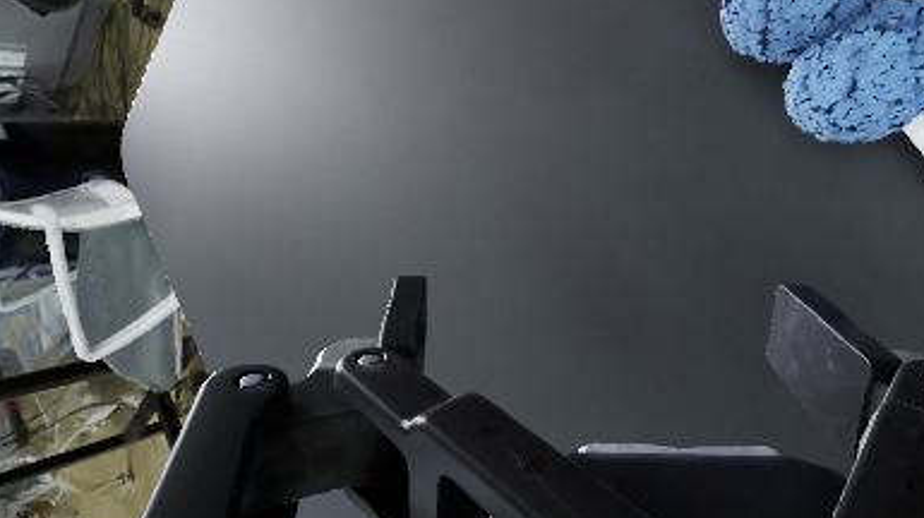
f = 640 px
Is the brush at (894, 68) right of the gripper or left of it? Answer in JSON. Answer: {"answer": "right"}
How far must I push the gripper forward so the fingertips line up with the brush at (894, 68) (inches)? Answer in JSON. Answer: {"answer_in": 2.5}
What's the z-distance of the surface at (459, 41) from the camera (inches)? Answer in JSON. Answer: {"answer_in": 15.9}
For the fingers to point straight at the surface at (517, 5), how much horizontal and vertical travel is needed (inches)? Answer in JSON. Use signs: + is left and up. Answer: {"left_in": 0.1, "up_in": 2.7}
hmm, the surface at (459, 41)... left of my hand or right? Answer in JSON. Answer: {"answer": "left"}
